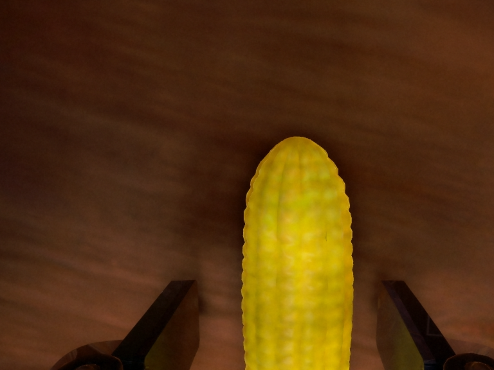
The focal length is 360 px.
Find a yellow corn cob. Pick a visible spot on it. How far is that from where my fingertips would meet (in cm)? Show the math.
Where the fingertips would meet: pixel (287, 305), depth ≈ 11.0 cm
Yellow corn cob: pixel (294, 314), depth ≈ 8.4 cm
Forward = object depth − fingertip depth = 8.4 − 11.0 = -2.6 cm
Right of the fingertips ≈ 0.2 cm
Down from the fingertips ≈ -0.7 cm
Straight-line distance = √(forward² + right² + down²) = √((-2.6)² + 0.2² + (-0.7)²) = 2.7 cm
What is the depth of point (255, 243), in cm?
8.7
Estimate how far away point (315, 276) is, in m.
0.082
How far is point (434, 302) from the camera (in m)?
0.116
